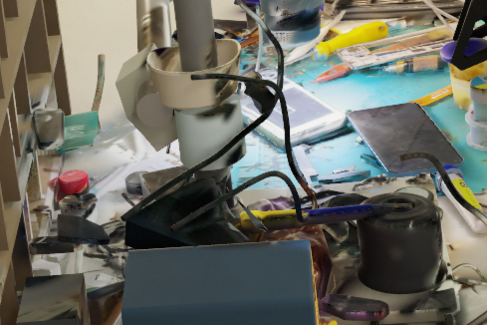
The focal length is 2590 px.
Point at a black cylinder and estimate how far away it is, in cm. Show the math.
Pixel: (411, 234)
Edges: (401, 192), (403, 294)
Size in the image = √((403 - 401)² + (294 - 192)²) = 102 px
Real size ≈ 9.1 cm
Distance = focal length × real size / size in the image = 2590 × 9.1 / 102 = 231.1 cm
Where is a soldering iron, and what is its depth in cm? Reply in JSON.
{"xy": [277, 216], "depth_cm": 218.8}
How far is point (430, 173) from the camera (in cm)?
249.5
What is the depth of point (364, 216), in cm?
219.5
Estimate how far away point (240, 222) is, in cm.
219.6
